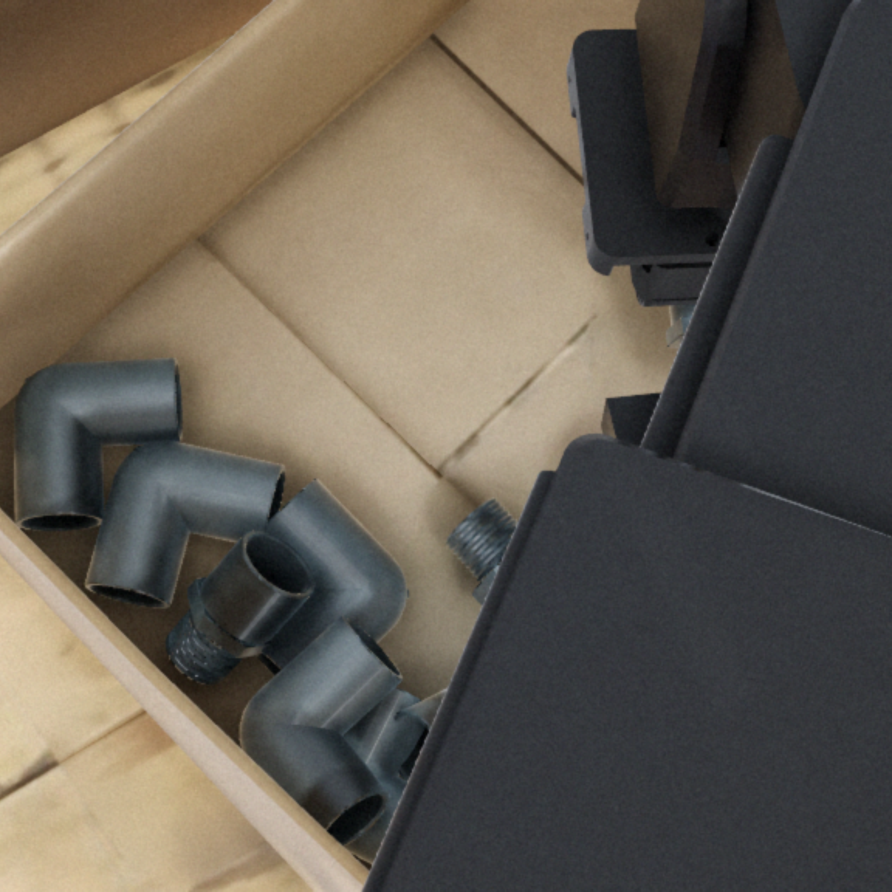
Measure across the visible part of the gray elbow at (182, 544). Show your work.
Physical span ≈ 4.8 cm
Endpoints: (166, 608), (207, 447)
Span in the image = √((207 − 166)² + (608 − 447)²) = 166 px
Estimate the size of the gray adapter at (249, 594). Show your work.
Physical span ≈ 4.7 cm
Endpoints: (176, 668), (294, 549)
Span in the image = √((294 − 176)² + (668 − 549)²) = 168 px
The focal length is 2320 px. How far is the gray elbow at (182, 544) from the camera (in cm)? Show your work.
Depth = focal length × physical span ÷ span in the image = 2320 × 4.8 ÷ 166 = 67.1 cm
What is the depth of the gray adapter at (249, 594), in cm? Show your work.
Depth = focal length × physical span ÷ span in the image = 2320 × 4.7 ÷ 168 = 64.9 cm
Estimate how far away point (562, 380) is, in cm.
72.6
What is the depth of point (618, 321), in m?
0.734
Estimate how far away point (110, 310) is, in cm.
70.1
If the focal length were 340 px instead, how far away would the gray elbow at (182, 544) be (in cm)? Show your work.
Depth = focal length × physical span ÷ span in the image = 340 × 4.8 ÷ 166 = 9.8 cm
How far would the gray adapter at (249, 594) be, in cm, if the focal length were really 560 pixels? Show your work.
Depth = focal length × physical span ÷ span in the image = 560 × 4.7 ÷ 168 = 15.7 cm
